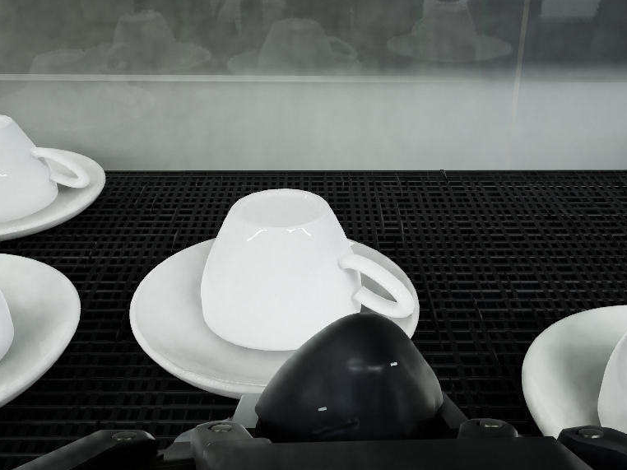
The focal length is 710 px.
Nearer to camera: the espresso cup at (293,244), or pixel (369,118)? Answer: espresso cup at (293,244)
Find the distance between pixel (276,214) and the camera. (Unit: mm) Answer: 285
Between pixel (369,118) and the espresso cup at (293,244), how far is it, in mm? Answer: 205
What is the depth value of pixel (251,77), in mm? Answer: 443
